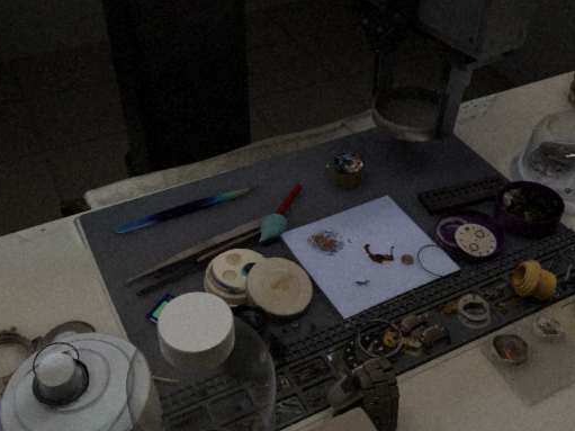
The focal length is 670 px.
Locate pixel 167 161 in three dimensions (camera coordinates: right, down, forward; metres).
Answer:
(-0.153, -0.069, 0.847)

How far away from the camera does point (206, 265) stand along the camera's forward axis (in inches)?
19.01

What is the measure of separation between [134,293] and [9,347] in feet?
0.28

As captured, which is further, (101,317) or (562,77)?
(562,77)

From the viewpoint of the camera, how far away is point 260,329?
15.71 inches

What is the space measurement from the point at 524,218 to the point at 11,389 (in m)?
0.38

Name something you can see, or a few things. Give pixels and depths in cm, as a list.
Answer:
- round cream lid [273,296]: 44.7 cm
- shallow round container [394,104]: 57.0 cm
- flat translucent bag [571,357]: 42.5 cm

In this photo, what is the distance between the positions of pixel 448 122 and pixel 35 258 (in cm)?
32.8

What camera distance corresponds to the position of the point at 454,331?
1.448 feet

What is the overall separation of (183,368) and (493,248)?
0.30 m

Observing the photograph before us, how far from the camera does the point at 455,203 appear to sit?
20.86 inches

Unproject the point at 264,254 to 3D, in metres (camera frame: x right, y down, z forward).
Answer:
(-0.017, 0.029, 0.495)

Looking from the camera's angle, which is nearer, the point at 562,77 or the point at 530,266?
the point at 530,266

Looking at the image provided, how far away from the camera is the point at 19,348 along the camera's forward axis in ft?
1.42

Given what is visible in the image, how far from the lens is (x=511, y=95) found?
66.9cm

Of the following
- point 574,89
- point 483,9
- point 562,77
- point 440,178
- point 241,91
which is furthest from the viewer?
point 241,91

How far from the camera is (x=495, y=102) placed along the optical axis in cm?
65.8

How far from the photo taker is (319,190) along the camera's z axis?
0.55 metres
